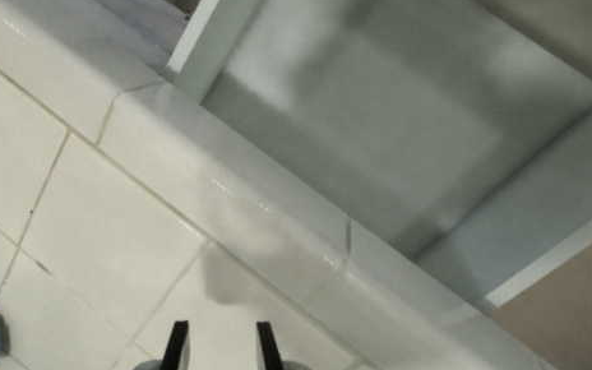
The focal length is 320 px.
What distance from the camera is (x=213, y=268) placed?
0.190 meters

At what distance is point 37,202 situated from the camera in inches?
7.31

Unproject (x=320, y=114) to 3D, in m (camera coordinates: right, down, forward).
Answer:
(0.017, -0.072, 0.333)

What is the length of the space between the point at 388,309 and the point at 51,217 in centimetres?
21.9

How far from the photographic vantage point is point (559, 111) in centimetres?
32.4

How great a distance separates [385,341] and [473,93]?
0.773 feet

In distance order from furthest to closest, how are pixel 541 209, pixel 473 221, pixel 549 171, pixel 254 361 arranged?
pixel 473 221 > pixel 549 171 > pixel 541 209 > pixel 254 361

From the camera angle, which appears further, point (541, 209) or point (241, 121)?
point (241, 121)

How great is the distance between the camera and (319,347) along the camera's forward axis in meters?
0.199

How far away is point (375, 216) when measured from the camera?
36.2 centimetres

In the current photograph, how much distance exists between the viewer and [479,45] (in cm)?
31.1

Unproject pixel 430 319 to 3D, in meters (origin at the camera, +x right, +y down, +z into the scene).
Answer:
(0.066, 0.072, 0.194)

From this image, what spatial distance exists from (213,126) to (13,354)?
27.0 centimetres

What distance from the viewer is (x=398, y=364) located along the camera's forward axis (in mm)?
196

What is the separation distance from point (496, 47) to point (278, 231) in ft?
0.855

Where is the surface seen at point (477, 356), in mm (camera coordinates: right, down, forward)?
(89, 90, 196)

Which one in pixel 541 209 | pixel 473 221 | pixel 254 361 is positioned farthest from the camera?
pixel 473 221

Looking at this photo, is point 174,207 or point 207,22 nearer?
point 174,207

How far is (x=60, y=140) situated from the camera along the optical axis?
0.172 meters

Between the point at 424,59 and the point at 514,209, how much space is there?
0.483 ft

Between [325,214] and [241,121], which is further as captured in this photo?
[241,121]

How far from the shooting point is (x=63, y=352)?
0.732 ft

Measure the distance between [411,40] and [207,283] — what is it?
10.72 inches
